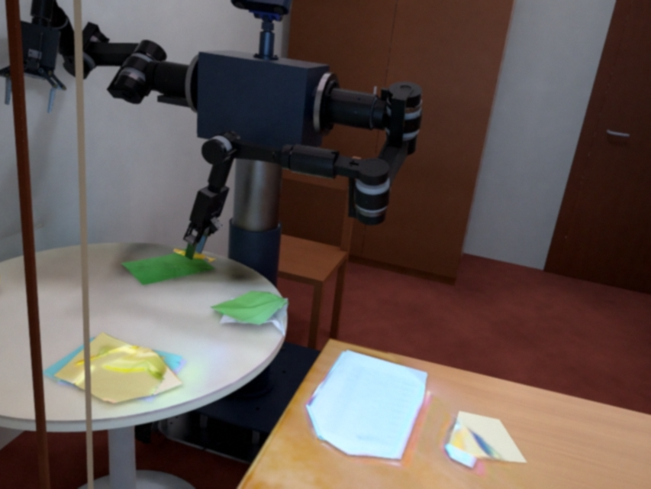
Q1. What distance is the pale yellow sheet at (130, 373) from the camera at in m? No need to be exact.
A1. about 1.1 meters

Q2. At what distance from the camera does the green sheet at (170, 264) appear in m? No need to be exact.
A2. about 1.6 meters

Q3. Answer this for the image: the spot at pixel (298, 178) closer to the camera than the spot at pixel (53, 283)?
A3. no

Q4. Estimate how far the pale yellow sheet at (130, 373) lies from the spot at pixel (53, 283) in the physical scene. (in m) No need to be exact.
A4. about 0.5 meters

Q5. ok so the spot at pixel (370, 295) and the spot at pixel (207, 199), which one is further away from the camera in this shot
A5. the spot at pixel (370, 295)

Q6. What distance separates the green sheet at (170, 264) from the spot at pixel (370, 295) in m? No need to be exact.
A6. about 1.8 meters

